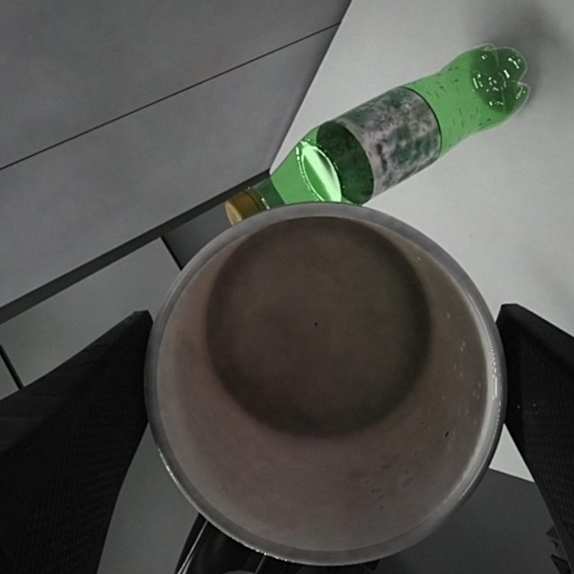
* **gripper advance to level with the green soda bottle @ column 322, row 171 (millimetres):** 180
